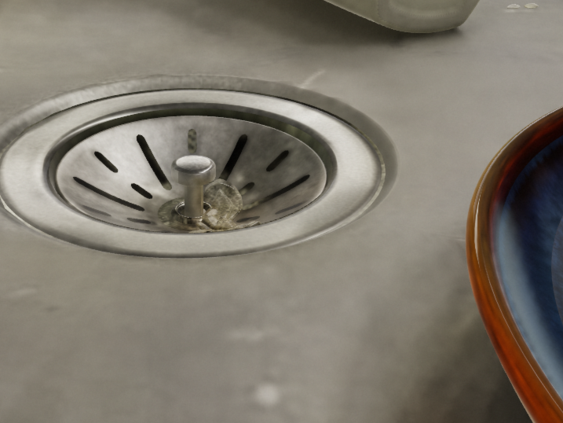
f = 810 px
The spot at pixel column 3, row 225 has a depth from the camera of 20.1 cm.
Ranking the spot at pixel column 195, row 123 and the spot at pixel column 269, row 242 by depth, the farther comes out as the spot at pixel column 195, row 123.
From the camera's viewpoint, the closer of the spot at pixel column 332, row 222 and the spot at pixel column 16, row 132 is the spot at pixel column 332, row 222.
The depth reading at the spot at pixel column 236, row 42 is 33.3 cm.
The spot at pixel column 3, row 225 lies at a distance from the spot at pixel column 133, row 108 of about 9.1 cm.
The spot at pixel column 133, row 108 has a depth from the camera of 28.1 cm.
